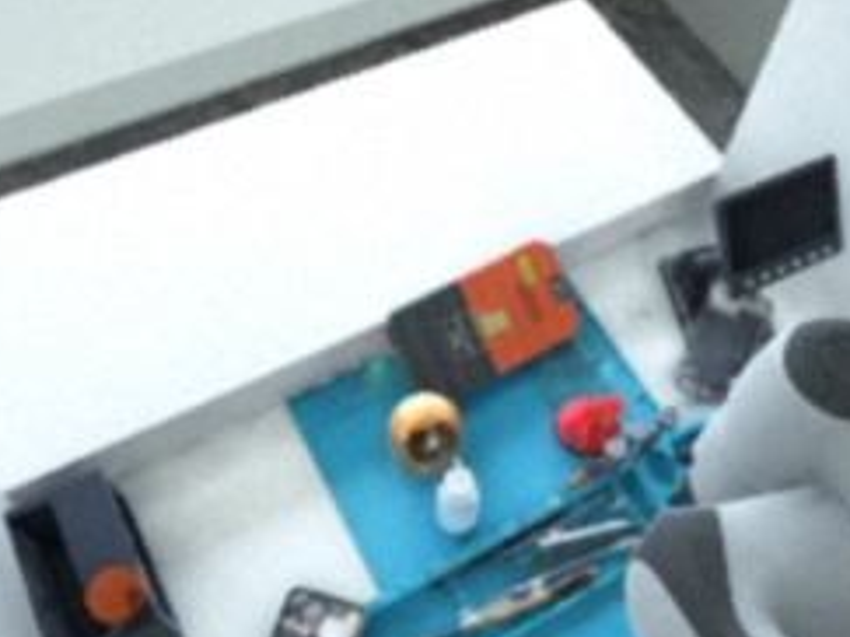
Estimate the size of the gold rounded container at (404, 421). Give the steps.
Real size ≈ 7.7 cm
Edge pixels: (425, 392), (425, 475)
Apparent size = 475 - 392 = 83 px
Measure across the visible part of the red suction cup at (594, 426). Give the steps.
Real size ≈ 6.3 cm
Edge pixels: (556, 431), (622, 424)
Apparent size = √((622 - 556)² + (431 - 424)²) = 66 px
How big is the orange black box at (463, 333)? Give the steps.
Real size ≈ 19.1 cm
Edge pixels: (402, 366), (566, 281)
Apparent size = √((566 - 402)² + (366 - 281)²) = 185 px
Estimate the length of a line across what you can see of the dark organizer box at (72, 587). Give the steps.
Real size ≈ 10.5 cm
Edge pixels: (31, 605), (149, 555)
Apparent size = √((149 - 31)² + (605 - 555)²) = 128 px
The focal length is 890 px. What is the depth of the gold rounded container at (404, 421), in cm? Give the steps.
Depth = focal length · real size / apparent size = 890 · 7.7 / 83 = 82.6 cm
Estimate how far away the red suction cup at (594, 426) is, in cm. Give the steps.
Depth = focal length · real size / apparent size = 890 · 6.3 / 66 = 85.0 cm
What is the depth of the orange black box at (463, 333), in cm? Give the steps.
Depth = focal length · real size / apparent size = 890 · 19.1 / 185 = 91.9 cm
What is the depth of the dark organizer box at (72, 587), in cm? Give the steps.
Depth = focal length · real size / apparent size = 890 · 10.5 / 128 = 73.0 cm
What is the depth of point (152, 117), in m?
2.071
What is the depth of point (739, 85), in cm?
226.1
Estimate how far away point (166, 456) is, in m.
0.835
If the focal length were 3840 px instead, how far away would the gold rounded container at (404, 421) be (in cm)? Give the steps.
Depth = focal length · real size / apparent size = 3840 · 7.7 / 83 = 356.2 cm
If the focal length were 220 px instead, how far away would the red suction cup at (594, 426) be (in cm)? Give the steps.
Depth = focal length · real size / apparent size = 220 · 6.3 / 66 = 21.0 cm
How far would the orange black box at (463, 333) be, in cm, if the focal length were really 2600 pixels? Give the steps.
Depth = focal length · real size / apparent size = 2600 · 19.1 / 185 = 268.4 cm
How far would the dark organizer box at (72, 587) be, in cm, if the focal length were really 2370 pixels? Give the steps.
Depth = focal length · real size / apparent size = 2370 · 10.5 / 128 = 194.4 cm
